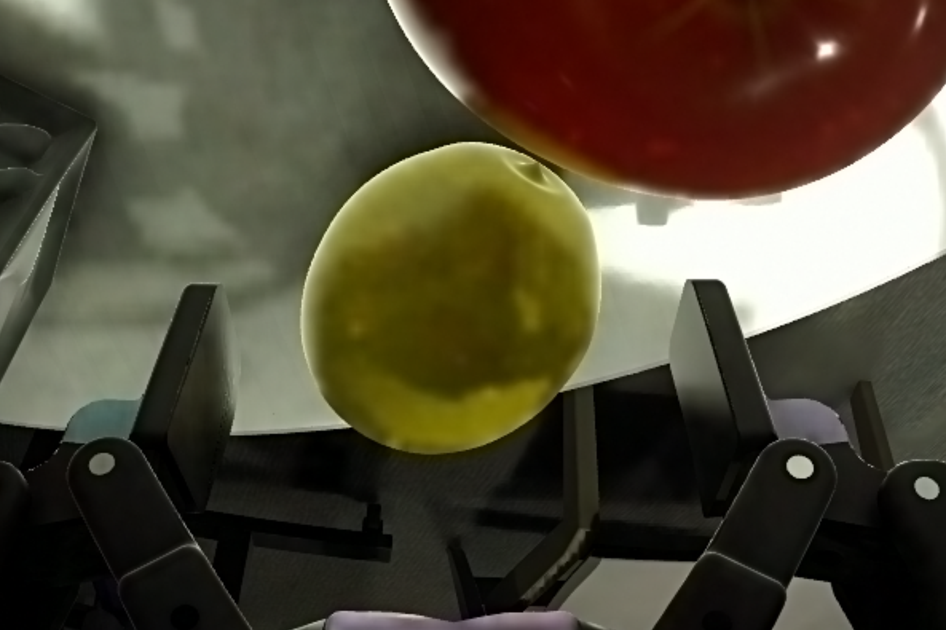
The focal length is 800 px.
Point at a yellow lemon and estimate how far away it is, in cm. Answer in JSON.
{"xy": [484, 241], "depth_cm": 12.4}
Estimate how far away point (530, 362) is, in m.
0.126
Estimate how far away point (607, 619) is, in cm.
106.4
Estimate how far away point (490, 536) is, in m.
1.610
